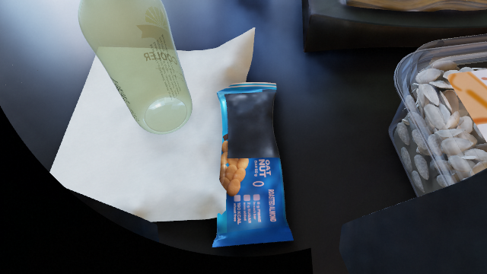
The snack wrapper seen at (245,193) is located 8.8 cm from the end effector's fingertips.
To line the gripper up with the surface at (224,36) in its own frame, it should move 2.1 cm to the left and 7.0 cm up.
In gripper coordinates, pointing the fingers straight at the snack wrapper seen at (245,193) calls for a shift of 0.1 cm to the left and 3.0 cm down.
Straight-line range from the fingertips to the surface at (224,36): 23.2 cm.
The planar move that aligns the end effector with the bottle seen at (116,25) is 6.6 cm to the left and 7.6 cm up.
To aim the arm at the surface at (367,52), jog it 11.4 cm to the right and 5.5 cm up.
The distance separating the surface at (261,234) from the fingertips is 8.2 cm.
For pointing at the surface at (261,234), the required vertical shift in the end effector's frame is down.
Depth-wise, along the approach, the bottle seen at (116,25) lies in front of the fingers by 6.7 cm.
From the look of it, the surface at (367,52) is 28.0 cm from the camera.
